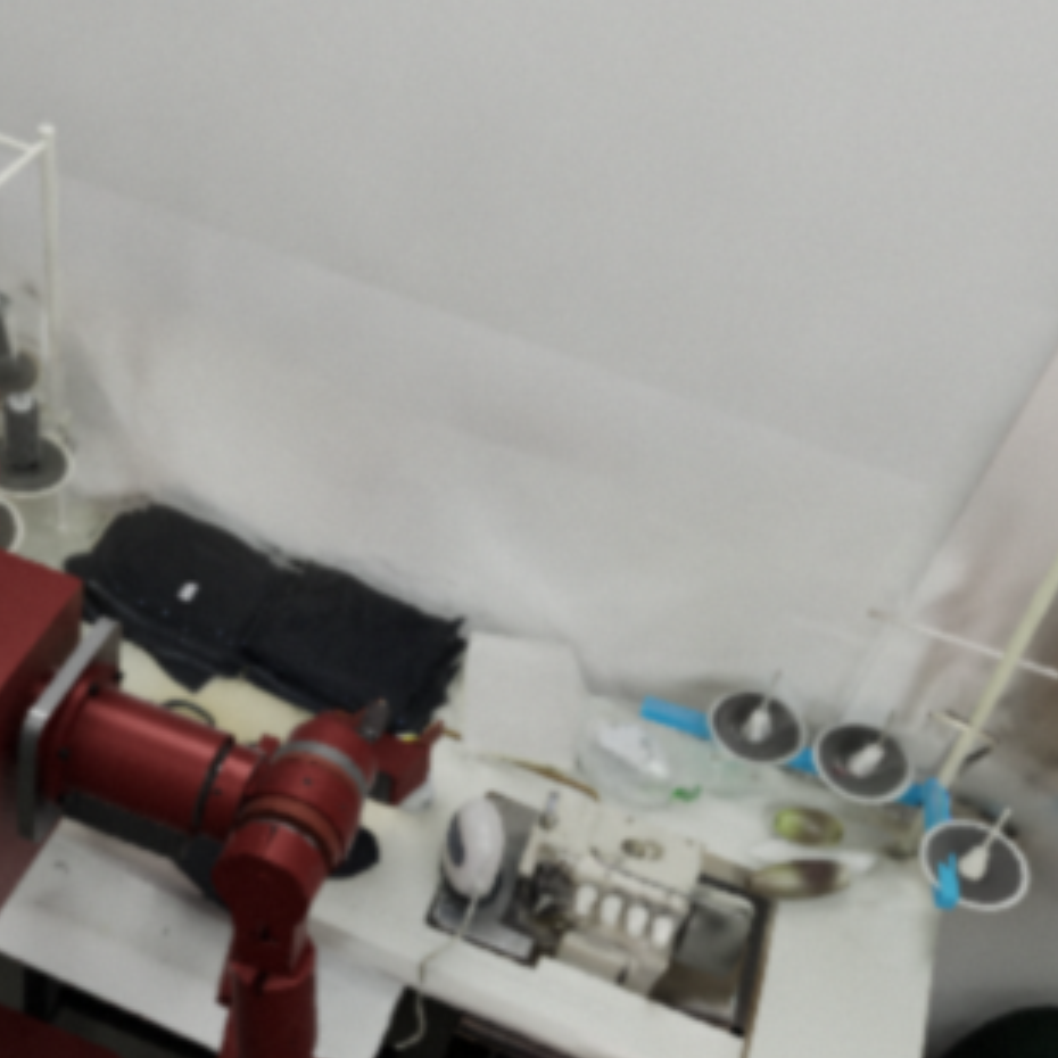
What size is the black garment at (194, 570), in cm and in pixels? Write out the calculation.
True size: about 20.8 cm
Endpoints: (123, 540), (265, 601)
Apparent size = sqrt((265 - 123)^2 + (601 - 540)^2) = 155 px
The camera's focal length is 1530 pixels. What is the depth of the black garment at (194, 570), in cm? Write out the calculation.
Distance from the camera = focal length * true size / apparent size = 1530 * 20.8 / 155 = 205.3 cm
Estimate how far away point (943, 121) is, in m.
1.488
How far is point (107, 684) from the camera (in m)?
1.293
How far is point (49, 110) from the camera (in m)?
1.840
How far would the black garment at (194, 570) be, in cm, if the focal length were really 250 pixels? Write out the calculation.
Distance from the camera = focal length * true size / apparent size = 250 * 20.8 / 155 = 33.5 cm
